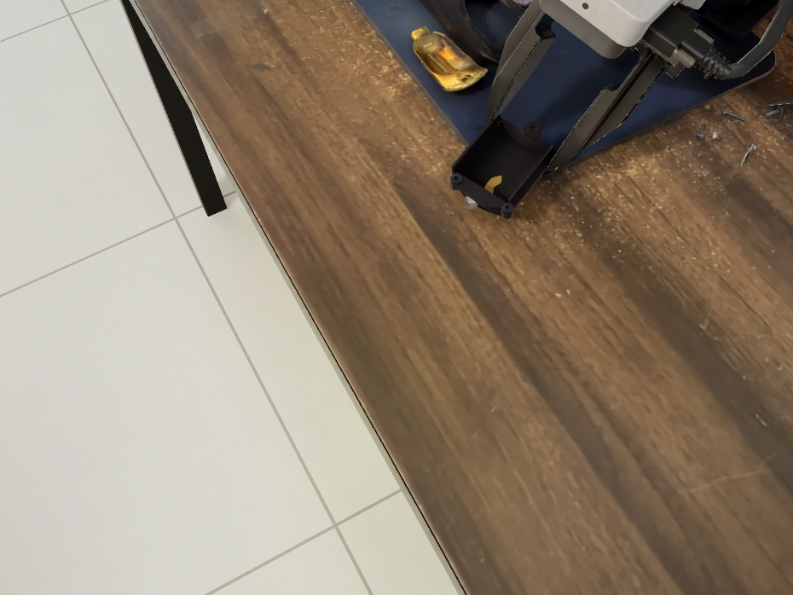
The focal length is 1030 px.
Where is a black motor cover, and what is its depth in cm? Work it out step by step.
Location: (502, 158)
Endpoints: (471, 142), (532, 187)
Apparent size = sqrt((532 - 471)^2 + (187 - 142)^2) = 76 px
Real size: about 3.8 cm
Distance = focal length * real size / apparent size = 1030 * 3.8 / 76 = 51.5 cm
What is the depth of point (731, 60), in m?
0.58
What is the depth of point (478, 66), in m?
0.58
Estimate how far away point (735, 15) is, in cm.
59.3
